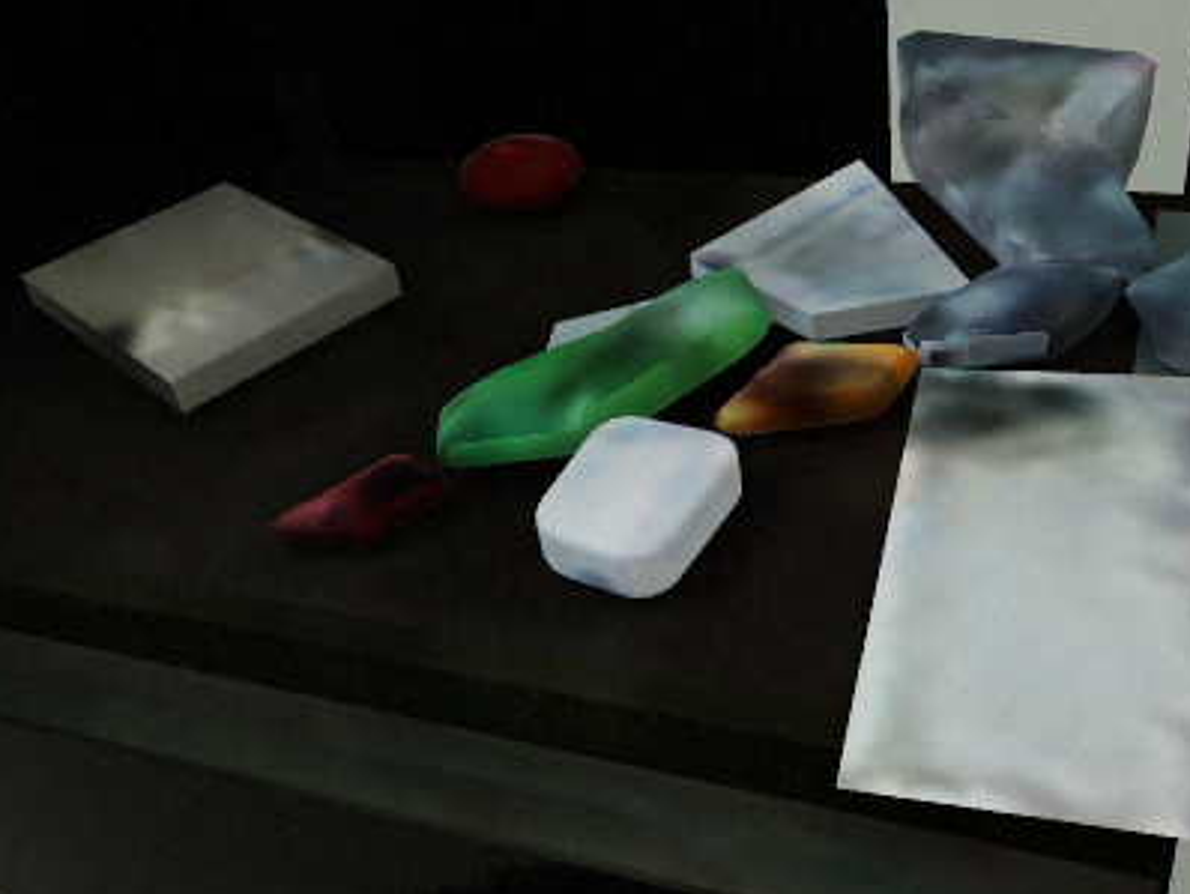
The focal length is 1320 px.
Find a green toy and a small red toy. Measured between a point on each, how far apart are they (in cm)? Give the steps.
Green toy: pixel (632, 360), depth ~ 34.7 cm
Small red toy: pixel (378, 512), depth ~ 32.9 cm
Gap across the image ~ 7.5 cm
Depth gap = 34.7 - 32.9 = 1.8 cm
Straight-line distance = sqrt(gap across the image**2 + depth gap**2) = sqrt(7.5**2 + 1.8**2) = 7.7 cm
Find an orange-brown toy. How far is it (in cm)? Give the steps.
Position in the image: (820, 372)
Edges: (738, 393), (914, 371)
Apparent size = sqrt((914 - 738)**2 + (393 - 371)**2) = 177 px
Real size ~ 4.8 cm
Distance from the camera = focal length * real size / apparent size = 1320 * 4.8 / 177 = 35.8 cm
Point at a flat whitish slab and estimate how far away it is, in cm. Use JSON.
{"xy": [1080, 542], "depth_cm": 28.9}
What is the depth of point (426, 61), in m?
0.723
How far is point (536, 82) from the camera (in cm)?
66.7
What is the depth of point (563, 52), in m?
0.640
